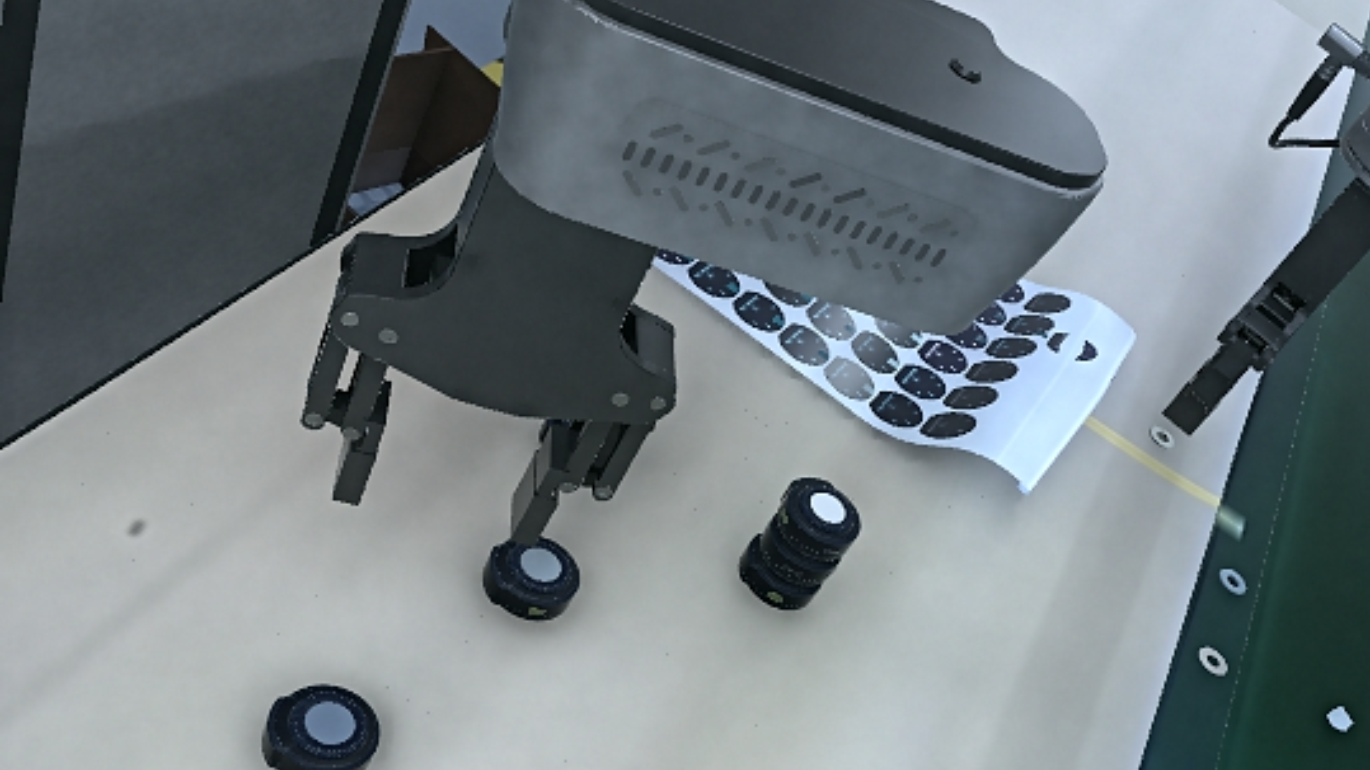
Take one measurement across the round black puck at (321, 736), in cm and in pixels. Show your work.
True size: about 3.1 cm
Endpoints: (269, 710), (371, 761)
Size in the image = sqrt((371 - 269)^2 + (761 - 710)^2) = 114 px
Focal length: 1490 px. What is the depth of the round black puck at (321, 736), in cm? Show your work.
Distance = focal length * true size / size in the image = 1490 * 3.1 / 114 = 40.5 cm
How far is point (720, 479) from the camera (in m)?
0.578
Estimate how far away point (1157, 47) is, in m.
1.110
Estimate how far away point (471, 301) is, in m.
0.358
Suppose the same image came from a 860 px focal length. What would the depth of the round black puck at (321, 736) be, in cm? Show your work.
Distance = focal length * true size / size in the image = 860 * 3.1 / 114 = 23.4 cm
